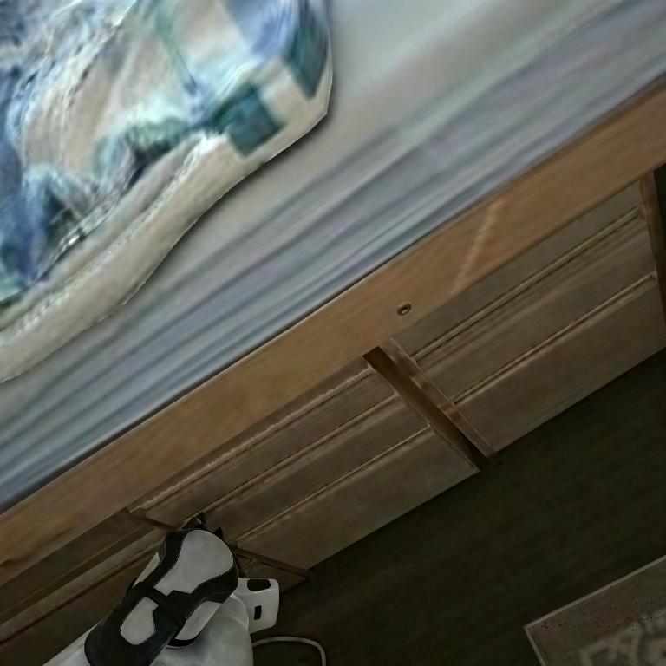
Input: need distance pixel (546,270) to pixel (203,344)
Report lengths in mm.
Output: 582 millimeters
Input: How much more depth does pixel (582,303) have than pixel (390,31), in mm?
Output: 559 millimeters
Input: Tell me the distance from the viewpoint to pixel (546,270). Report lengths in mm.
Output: 1100 millimeters
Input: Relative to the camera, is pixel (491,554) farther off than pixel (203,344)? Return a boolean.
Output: true
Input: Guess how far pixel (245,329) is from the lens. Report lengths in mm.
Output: 706 millimeters
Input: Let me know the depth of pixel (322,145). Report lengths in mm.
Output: 620 millimeters
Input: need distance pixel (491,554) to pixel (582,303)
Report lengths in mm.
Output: 550 millimeters
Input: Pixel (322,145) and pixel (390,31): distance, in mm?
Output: 108 millimeters
